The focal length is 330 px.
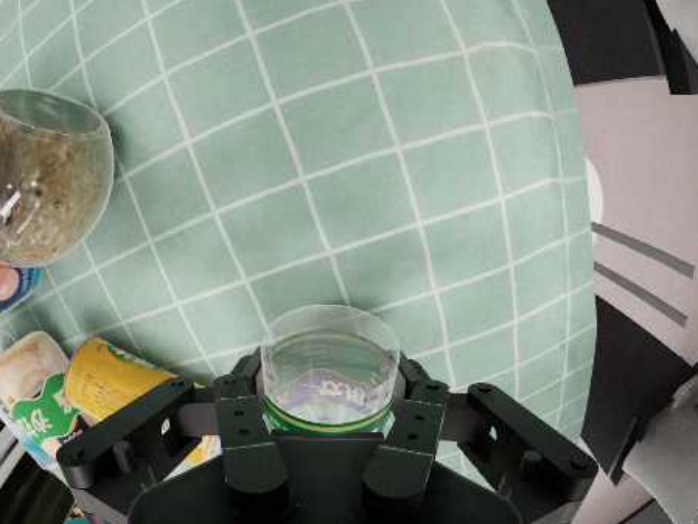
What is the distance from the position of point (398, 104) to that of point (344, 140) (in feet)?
0.102

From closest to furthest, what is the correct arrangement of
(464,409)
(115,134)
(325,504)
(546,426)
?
1. (325,504)
2. (546,426)
3. (464,409)
4. (115,134)

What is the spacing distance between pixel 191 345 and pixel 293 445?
0.131 m

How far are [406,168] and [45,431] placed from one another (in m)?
0.285

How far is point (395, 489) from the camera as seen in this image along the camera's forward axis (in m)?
0.049

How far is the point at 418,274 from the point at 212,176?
11.6cm

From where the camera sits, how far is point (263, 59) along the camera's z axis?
0.422ft

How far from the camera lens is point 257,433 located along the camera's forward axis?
0.068 metres

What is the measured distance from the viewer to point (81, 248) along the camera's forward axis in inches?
5.99

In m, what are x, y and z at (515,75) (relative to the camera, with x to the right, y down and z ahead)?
(0.086, -0.096, 0.135)

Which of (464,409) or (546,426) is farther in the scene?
(464,409)

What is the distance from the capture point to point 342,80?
0.441 feet

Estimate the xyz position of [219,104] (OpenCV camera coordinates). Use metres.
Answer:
(-0.060, -0.075, 0.134)

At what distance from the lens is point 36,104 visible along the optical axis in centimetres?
8.6

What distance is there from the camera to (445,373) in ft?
0.631

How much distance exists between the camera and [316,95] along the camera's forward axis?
13.7cm

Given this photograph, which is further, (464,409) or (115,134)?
(115,134)

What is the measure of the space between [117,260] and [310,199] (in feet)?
0.391

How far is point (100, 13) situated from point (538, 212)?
0.897 ft

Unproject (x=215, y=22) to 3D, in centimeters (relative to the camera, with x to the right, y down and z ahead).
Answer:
(-6.3, -11.7, 11.9)

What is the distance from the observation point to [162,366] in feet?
0.594

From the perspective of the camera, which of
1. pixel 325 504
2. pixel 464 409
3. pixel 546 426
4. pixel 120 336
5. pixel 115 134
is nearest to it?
pixel 325 504

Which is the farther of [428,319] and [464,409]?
[428,319]
